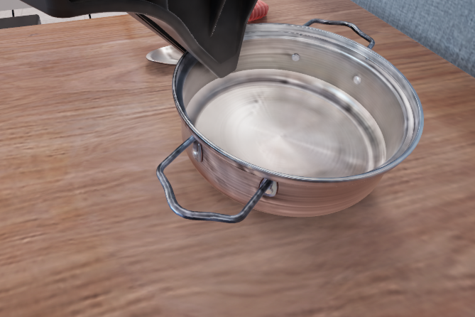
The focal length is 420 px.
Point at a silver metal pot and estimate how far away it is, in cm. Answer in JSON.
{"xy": [338, 101], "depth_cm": 21.0}
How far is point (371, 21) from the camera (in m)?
0.35
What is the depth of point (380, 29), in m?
0.34
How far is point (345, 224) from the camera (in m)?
0.18
